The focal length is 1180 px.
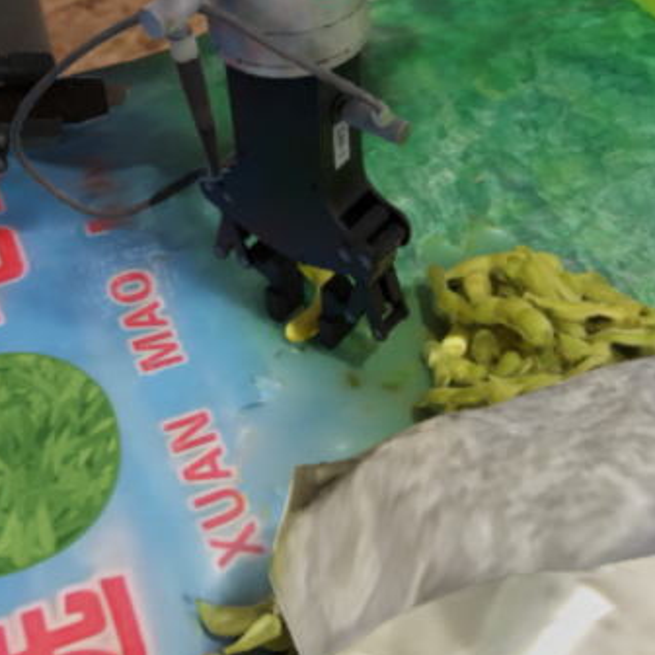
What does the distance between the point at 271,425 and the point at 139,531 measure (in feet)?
0.238

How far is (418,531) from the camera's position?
0.348 meters

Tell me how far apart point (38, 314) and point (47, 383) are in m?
0.041

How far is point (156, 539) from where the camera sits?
0.457 m

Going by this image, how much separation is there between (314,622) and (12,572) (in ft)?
0.490

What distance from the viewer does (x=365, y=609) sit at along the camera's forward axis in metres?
0.349

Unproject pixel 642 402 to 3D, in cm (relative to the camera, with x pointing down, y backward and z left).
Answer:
(2.3, -36.2, -9.6)

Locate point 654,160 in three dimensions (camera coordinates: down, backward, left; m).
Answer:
(-0.083, -0.594, -0.162)

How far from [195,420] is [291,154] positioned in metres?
0.124

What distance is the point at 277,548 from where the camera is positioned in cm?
37.3

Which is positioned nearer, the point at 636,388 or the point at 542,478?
the point at 542,478

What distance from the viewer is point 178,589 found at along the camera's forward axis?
0.440 metres

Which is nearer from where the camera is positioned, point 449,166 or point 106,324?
point 106,324

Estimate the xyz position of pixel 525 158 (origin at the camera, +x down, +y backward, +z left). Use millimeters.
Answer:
(-85, -605, -100)

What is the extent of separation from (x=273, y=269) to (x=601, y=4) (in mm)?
306

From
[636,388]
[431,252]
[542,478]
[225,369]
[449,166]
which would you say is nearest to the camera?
[542,478]

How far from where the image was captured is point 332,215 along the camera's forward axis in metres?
0.450

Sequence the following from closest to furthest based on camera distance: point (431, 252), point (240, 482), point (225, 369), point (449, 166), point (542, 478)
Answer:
point (542, 478) < point (240, 482) < point (225, 369) < point (431, 252) < point (449, 166)

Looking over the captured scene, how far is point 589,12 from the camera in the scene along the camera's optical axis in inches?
27.14

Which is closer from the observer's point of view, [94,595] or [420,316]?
[94,595]

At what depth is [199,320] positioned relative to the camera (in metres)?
0.538

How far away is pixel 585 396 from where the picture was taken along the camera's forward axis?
370 mm

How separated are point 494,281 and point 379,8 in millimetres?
241
